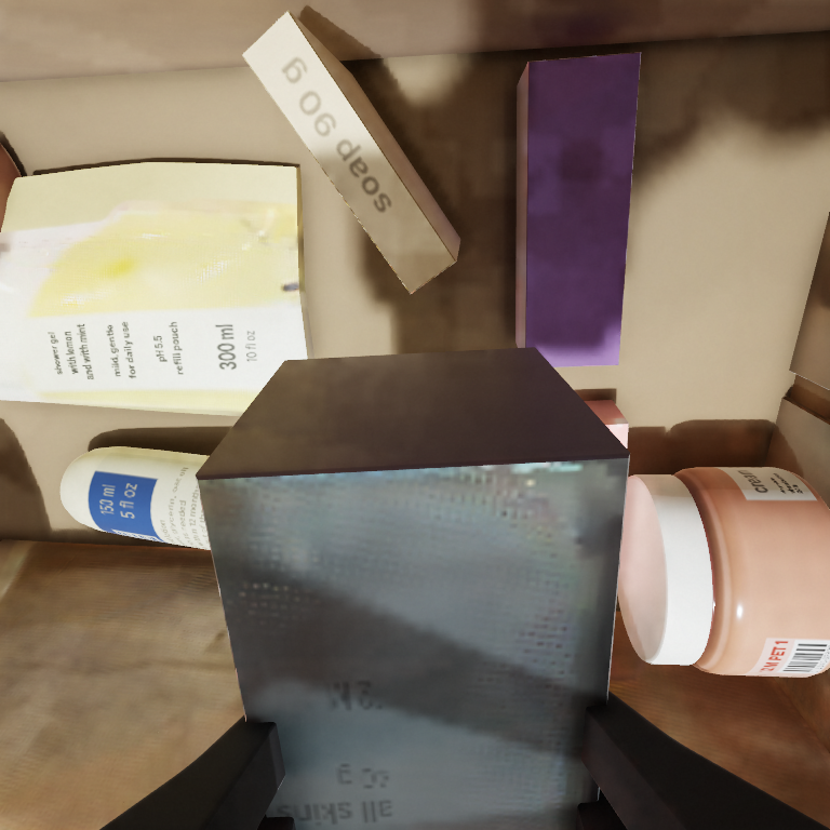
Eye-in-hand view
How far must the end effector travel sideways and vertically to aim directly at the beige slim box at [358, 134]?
18 mm to the left / 111 mm up
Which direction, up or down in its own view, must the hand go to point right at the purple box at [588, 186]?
up
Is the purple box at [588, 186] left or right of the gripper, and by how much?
62 mm to the right
